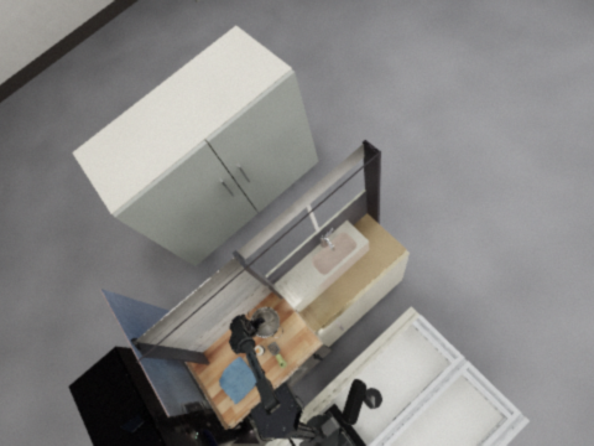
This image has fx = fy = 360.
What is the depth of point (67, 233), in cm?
221.8
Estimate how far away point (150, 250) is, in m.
2.044
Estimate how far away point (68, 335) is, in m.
1.950
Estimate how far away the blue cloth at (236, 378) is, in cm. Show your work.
Actual size: about 10.7 cm
Edge pixels: (226, 367), (248, 392)
Size in pixels = sqrt((248 - 226)^2 + (392 - 367)^2) = 33 px
Distance = focal length * actual size / size in pixels = 360 * 10.7 / 33 = 116.7 cm
